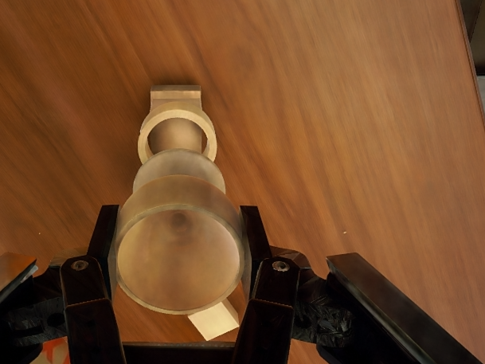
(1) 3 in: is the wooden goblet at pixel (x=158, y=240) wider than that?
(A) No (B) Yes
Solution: (A) No
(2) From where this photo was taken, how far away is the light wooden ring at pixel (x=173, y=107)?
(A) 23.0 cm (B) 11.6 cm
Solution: (A) 23.0 cm
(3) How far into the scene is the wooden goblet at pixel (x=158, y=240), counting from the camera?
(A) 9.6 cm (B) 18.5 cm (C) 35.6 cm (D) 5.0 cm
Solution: (B) 18.5 cm
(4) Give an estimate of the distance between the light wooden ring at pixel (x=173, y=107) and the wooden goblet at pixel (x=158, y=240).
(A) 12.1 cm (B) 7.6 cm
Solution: (B) 7.6 cm
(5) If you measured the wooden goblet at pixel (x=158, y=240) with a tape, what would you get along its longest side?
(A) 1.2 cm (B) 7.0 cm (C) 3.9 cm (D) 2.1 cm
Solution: (B) 7.0 cm
